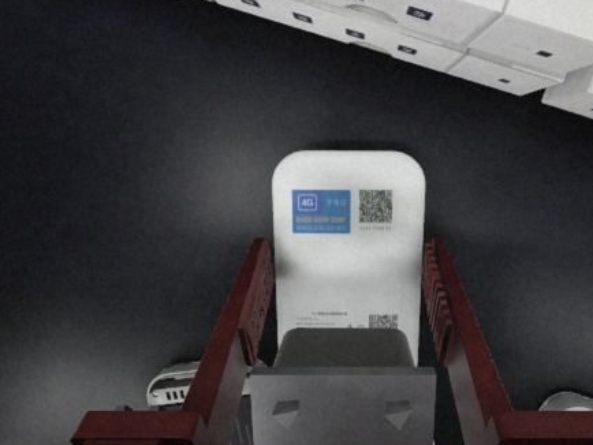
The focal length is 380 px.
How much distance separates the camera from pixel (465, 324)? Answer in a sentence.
Pixel (465, 324) is at a depth of 0.11 m.
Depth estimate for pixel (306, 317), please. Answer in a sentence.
The depth at pixel (306, 317) is 0.17 m.
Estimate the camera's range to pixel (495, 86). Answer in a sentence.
From the viewpoint of this photo, pixel (495, 86) is 0.16 m away.
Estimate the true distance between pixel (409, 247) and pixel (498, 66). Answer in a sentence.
Pixel (409, 247) and pixel (498, 66) sit about 0.08 m from each other.
